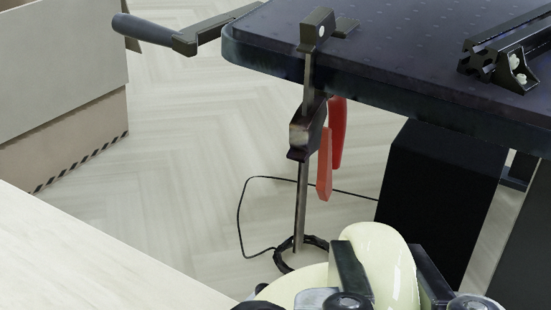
depth to point (77, 81): 1.46 metres
camera depth of point (21, 286): 0.34 metres
lens-to-point (60, 6) distance: 1.34 metres
